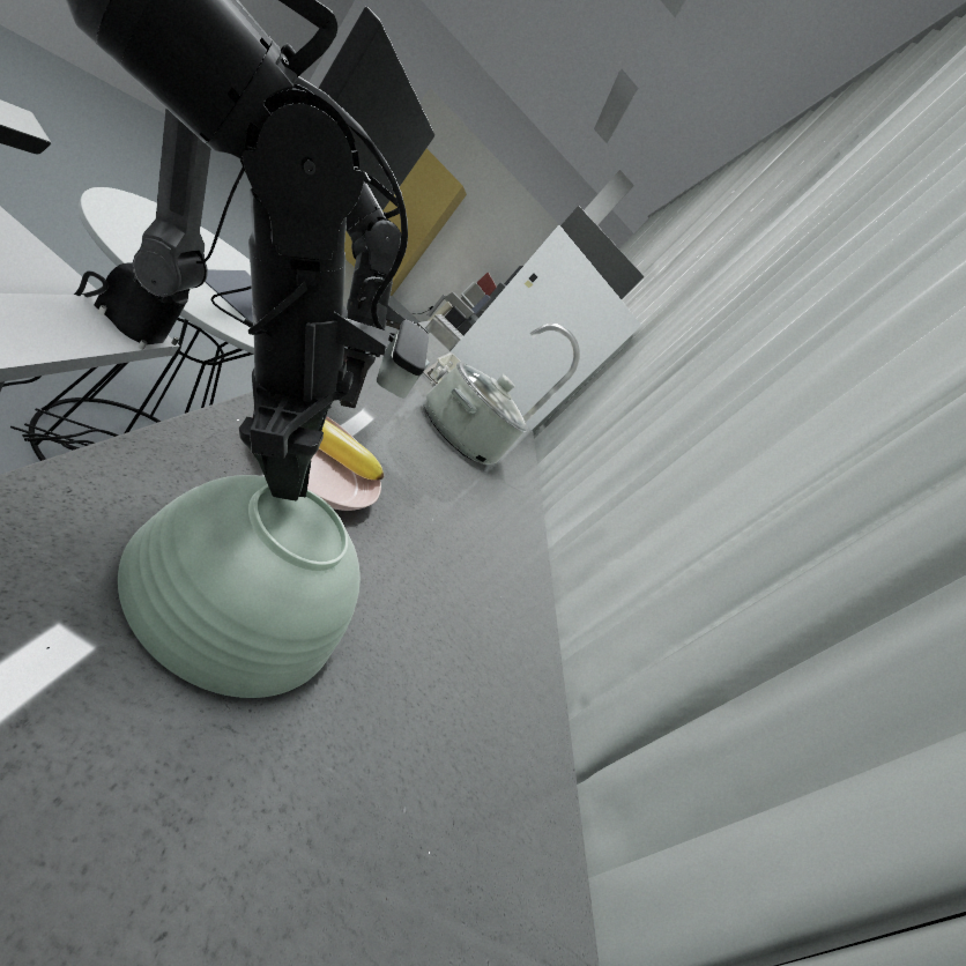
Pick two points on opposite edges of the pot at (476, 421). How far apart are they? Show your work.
Physical span: about 25.4 cm
Opposite edges: (432, 381), (504, 454)
Span in the image = sqrt((504 - 432)^2 + (454 - 381)^2) = 103 px
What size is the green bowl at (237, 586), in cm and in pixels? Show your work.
Physical span: about 16.9 cm
Opposite edges: (166, 506), (324, 664)
Span in the image = sqrt((324 - 166)^2 + (664 - 506)^2) = 223 px
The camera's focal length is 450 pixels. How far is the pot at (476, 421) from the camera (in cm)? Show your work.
Distance = focal length * physical span / span in the image = 450 * 25.4 / 103 = 111.0 cm
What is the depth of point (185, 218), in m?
0.616
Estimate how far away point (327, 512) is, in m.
0.396
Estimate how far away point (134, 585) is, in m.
0.311
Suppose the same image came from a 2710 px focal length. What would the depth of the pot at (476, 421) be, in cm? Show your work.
Distance = focal length * physical span / span in the image = 2710 * 25.4 / 103 = 668.3 cm
